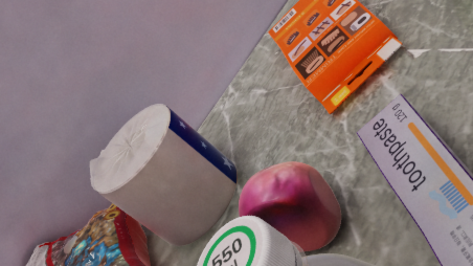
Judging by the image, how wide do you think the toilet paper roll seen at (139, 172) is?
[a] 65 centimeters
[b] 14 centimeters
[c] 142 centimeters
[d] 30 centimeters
b
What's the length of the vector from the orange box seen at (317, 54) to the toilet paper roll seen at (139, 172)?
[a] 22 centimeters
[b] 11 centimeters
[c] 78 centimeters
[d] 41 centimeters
a
